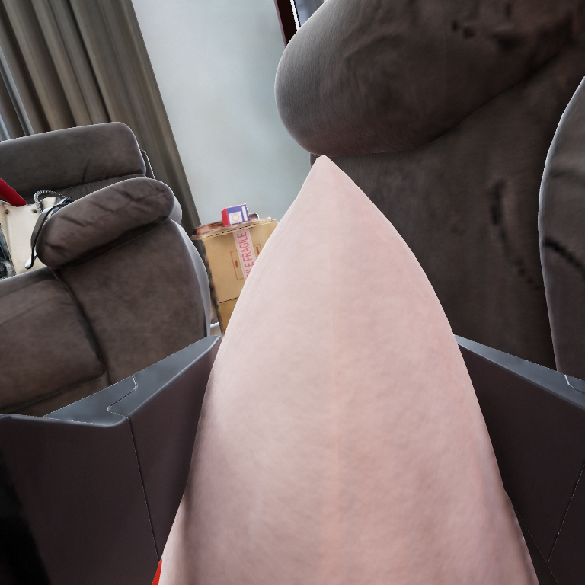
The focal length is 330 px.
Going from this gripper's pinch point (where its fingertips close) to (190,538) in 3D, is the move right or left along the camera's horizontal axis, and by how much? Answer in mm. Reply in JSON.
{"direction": "left", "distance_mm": 32}

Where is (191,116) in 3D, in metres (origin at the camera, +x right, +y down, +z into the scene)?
(-0.525, -0.918, 1.712)

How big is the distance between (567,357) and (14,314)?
76.7 centimetres

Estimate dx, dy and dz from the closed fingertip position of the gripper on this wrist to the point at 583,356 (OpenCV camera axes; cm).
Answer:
(9.9, 0.5, 1.5)

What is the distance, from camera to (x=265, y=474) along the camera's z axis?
5.4cm

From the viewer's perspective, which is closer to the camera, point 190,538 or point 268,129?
point 190,538

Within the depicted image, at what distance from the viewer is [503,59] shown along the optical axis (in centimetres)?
13.2

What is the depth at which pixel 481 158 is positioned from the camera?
15.5 centimetres

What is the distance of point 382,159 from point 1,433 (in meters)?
0.230

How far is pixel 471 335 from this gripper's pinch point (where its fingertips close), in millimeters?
124

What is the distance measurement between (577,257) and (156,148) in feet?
5.846

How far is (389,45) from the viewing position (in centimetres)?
15.5

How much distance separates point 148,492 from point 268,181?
1.924 meters

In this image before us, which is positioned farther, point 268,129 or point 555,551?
point 268,129

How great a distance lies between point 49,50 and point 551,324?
6.627 ft

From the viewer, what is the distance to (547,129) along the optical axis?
139mm

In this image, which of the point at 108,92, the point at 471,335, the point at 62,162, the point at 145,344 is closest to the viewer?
the point at 471,335

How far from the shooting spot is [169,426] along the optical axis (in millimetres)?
71

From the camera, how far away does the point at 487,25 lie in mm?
128

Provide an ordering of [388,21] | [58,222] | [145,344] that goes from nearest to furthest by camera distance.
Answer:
1. [388,21]
2. [58,222]
3. [145,344]

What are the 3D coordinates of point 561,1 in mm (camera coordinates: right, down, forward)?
(100, -108, 122)

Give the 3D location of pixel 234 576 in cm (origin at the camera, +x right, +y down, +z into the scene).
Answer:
(-1.0, 4.9, 5.6)

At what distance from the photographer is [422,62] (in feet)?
0.482

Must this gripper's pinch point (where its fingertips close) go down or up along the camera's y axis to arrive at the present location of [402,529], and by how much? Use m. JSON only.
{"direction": "down", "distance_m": 0.017}

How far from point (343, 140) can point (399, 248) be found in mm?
200

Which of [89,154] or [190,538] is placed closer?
[190,538]

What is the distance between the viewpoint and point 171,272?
2.269ft
